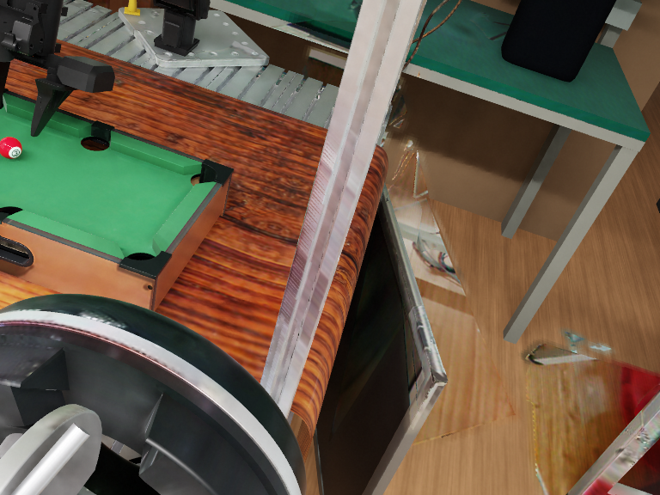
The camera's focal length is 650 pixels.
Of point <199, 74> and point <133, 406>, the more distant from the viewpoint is point <199, 74>.
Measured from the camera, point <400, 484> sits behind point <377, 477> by 47.2 centimetres.
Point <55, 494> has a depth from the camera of 30.8 centimetres.
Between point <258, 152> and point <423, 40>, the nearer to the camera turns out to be point <258, 152>.
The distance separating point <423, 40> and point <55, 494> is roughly 148.4 centimetres.
